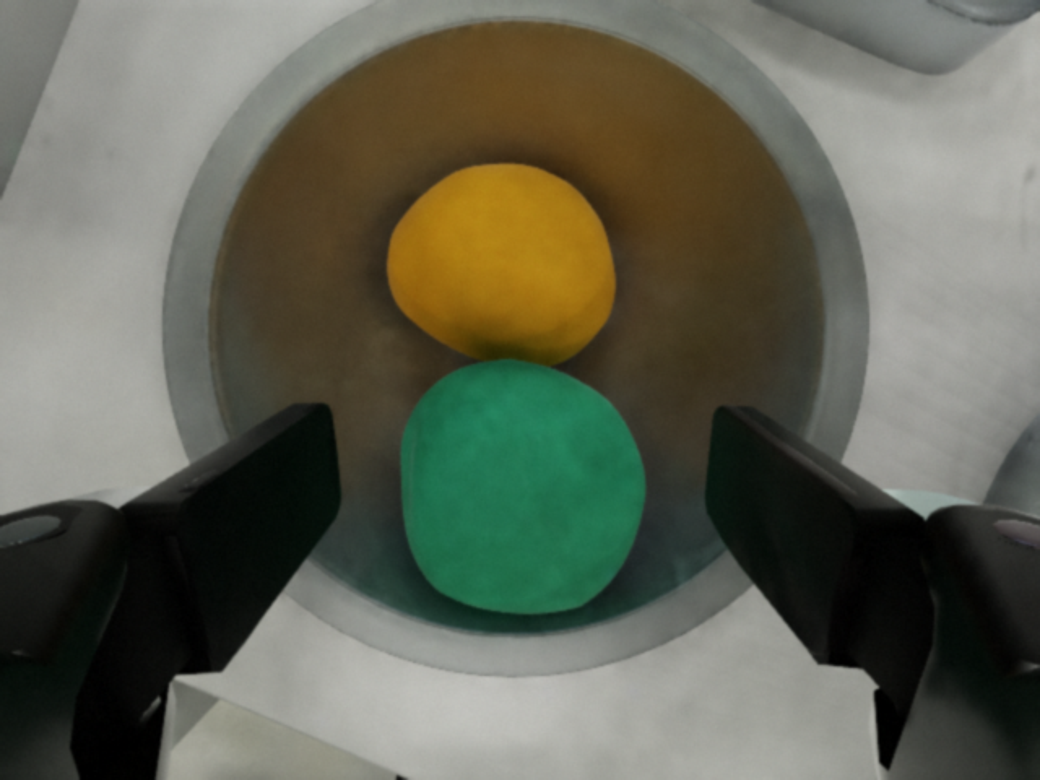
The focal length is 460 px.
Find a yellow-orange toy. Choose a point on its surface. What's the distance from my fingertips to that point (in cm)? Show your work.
Where the fingertips would meet: at (521, 444), depth: about 9.3 cm
Yellow-orange toy: at (519, 251), depth: about 10.7 cm
Forward = object depth - fingertip depth = 10.7 - 9.3 = 1.4 cm
Right of the fingertips: about 0.0 cm
Down from the fingertips: about -4.3 cm
Distance = sqrt(forward^2 + right^2 + down^2) = sqrt(1.4^2 + 0.0^2 + (-4.3)^2) = 4.5 cm
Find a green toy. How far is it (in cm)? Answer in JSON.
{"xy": [524, 498], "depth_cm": 9.5}
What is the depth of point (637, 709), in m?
0.11
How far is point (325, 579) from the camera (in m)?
0.11
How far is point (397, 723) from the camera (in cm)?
11.2
